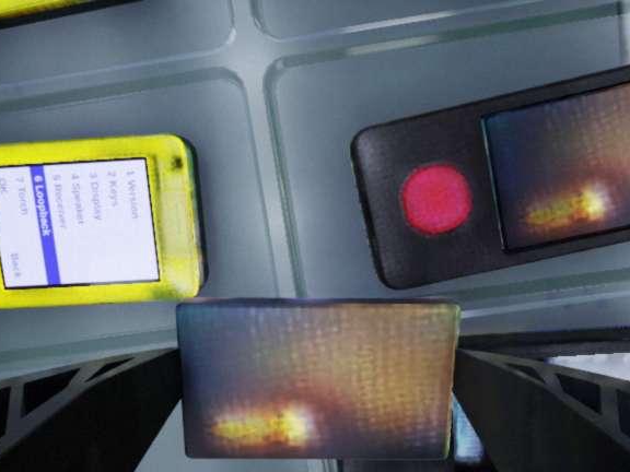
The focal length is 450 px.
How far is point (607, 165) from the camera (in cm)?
13.9
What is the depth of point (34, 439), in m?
0.062
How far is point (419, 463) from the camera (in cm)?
15.6
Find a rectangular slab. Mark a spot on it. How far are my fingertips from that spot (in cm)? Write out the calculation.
Where the fingertips would meet: pixel (317, 388), depth ≈ 11.6 cm
Rectangular slab: pixel (248, 349), depth ≈ 11.0 cm
Forward = object depth - fingertip depth = 11.0 - 11.6 = -0.6 cm
Right of the fingertips ≈ -1.7 cm
Down from the fingertips ≈ -1.2 cm
Straight-line distance = √(forward² + right² + down²) = √((-0.6)² + (-1.7)² + (-1.2)²) = 2.2 cm
